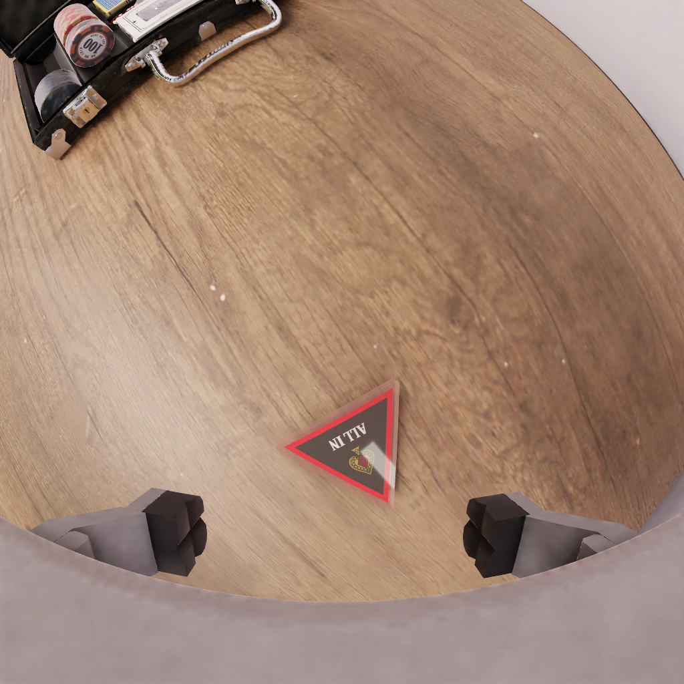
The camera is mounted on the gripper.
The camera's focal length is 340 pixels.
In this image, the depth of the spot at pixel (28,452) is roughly 0.160 m.
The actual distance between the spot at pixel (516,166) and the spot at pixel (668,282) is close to 0.160 m.
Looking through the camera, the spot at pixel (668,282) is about 0.172 m away.
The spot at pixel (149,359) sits 0.164 m from the camera.
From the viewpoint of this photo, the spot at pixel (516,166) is 0.170 m away.
